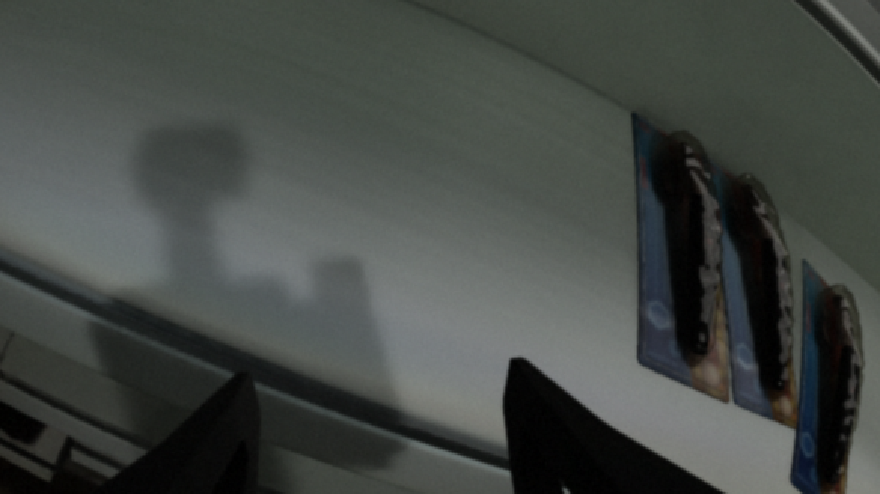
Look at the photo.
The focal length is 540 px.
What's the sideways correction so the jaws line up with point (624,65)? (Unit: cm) right: 18.2 centimeters
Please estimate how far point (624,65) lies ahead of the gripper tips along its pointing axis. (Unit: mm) ~297 millimeters
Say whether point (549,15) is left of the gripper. nope
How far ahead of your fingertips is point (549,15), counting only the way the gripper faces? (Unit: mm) ~305 millimeters
